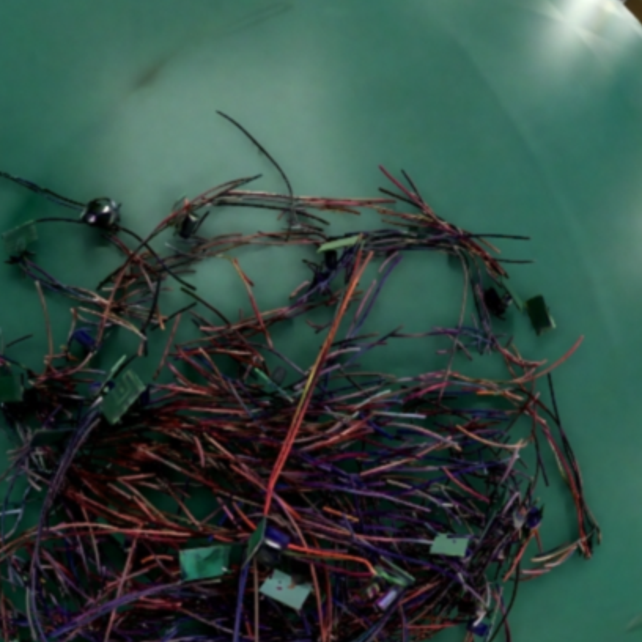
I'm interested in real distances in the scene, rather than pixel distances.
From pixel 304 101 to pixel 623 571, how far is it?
0.428 metres

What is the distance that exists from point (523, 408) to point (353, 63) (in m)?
0.295

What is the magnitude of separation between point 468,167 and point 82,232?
27.9cm

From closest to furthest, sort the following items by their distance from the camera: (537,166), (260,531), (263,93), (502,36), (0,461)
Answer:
(260,531) < (0,461) < (263,93) < (537,166) < (502,36)

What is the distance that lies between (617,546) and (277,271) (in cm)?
31.6

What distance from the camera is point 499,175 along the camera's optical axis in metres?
0.320

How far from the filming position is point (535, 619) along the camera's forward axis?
221mm

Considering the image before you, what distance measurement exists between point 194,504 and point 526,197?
324 mm

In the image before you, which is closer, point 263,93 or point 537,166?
point 263,93

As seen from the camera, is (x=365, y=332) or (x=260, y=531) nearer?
(x=260, y=531)

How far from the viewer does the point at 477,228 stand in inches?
11.70

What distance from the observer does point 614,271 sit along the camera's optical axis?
319 millimetres

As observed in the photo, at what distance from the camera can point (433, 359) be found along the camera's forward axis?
259mm

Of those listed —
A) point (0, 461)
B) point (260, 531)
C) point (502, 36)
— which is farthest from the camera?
point (502, 36)

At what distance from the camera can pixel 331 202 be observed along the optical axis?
0.278 metres

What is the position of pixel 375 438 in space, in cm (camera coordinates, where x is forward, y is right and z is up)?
(23.7, 3.2, -6.4)

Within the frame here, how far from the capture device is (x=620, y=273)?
12.64 inches

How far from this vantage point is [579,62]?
0.432 meters

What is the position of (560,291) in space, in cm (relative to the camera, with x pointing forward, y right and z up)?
(29.7, 18.1, 2.7)

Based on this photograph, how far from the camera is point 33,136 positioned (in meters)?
0.262

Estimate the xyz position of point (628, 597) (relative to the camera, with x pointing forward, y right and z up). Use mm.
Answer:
(238, 258, -194)

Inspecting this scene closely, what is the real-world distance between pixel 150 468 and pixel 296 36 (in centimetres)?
36.4

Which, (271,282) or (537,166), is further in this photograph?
(537,166)
